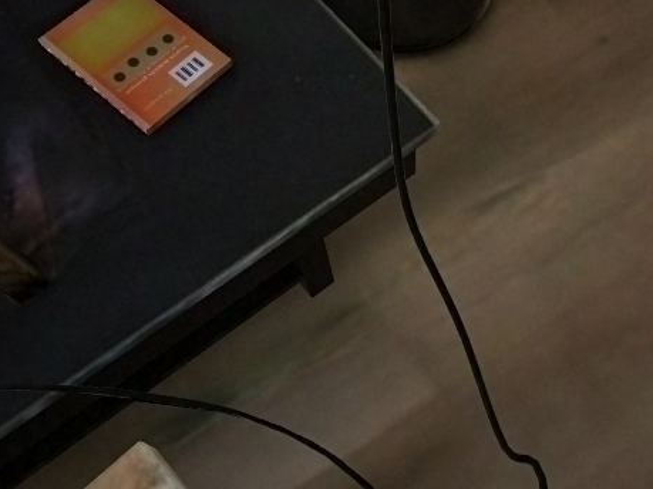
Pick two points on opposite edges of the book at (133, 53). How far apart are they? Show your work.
True size: about 13.6 cm
Opposite edges: (99, 94), (170, 11)
Size in pixels = sqrt((170 - 99)^2 + (94 - 11)^2) = 109 px
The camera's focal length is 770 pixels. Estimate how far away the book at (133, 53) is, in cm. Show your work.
Depth = focal length * true size / size in pixels = 770 * 13.6 / 109 = 96.1 cm
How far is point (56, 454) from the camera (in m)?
1.01
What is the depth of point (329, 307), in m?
1.21
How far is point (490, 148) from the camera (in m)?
1.34
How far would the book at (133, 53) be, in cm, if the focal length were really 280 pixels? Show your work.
Depth = focal length * true size / size in pixels = 280 * 13.6 / 109 = 34.9 cm
